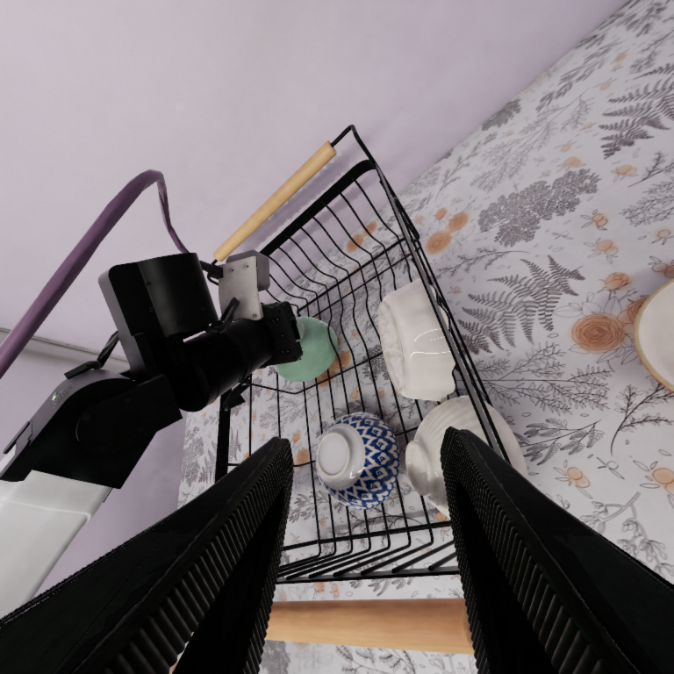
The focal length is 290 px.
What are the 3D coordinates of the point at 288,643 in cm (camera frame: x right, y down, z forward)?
(-6.4, 40.5, 38.7)

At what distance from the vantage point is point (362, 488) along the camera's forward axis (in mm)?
328

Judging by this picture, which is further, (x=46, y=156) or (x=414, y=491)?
(x=46, y=156)

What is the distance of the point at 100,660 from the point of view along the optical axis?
0.029 m

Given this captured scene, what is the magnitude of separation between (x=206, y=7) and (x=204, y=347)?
38.0cm

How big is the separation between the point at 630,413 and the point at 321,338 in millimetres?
356

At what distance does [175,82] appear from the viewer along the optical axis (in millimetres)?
365

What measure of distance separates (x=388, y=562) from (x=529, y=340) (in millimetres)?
265

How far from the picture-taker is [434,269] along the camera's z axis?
44.0cm

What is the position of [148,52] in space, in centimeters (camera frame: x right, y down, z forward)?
(-21.8, -33.0, 34.0)

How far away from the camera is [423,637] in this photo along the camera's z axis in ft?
0.445

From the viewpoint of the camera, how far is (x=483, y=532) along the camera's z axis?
0.072m

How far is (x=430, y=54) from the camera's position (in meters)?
0.393

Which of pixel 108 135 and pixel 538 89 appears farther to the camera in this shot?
pixel 538 89

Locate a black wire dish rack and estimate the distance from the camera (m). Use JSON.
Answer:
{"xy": [229, 245], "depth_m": 0.462}

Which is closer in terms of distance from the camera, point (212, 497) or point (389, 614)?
point (212, 497)

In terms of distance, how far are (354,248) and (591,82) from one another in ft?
1.280

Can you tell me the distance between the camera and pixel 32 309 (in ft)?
0.355
